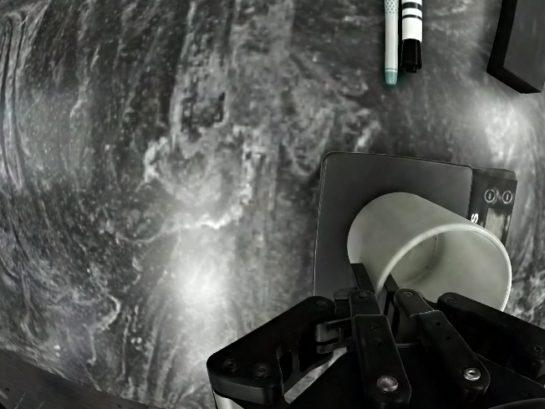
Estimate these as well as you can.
Euclidean distance the white marker seen at 391,69 to the black rectangular block seen at 525,36 ... 5.4 inches
deeper object, the white marker seen at 391,69 vs the spot at pixel 327,322 ... the white marker seen at 391,69
the spot at pixel 458,244 camera distance ... 7.1 inches
depth of the black rectangular block seen at 525,36 ... 6.9 inches
the spot at pixel 321,335 distance to camera ... 4.4 inches
d(the spot at pixel 275,334, the spot at pixel 321,335) ... 1.1 inches
